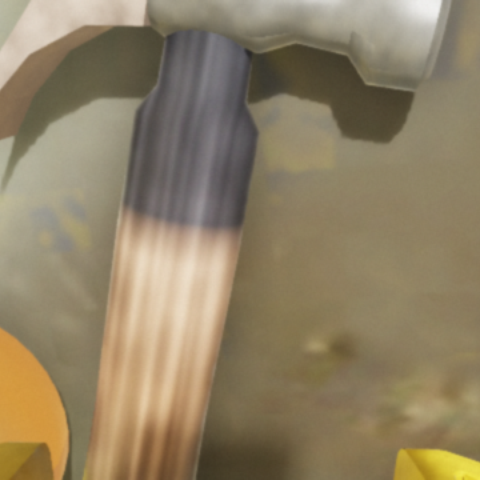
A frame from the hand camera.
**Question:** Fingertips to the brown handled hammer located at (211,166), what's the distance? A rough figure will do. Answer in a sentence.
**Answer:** Measured at the fingertips, my distance to the brown handled hammer located at (211,166) is 3 in.

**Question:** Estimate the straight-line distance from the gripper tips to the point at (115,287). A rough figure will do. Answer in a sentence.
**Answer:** The gap from the gripper tips to the point at (115,287) is around 3 in.

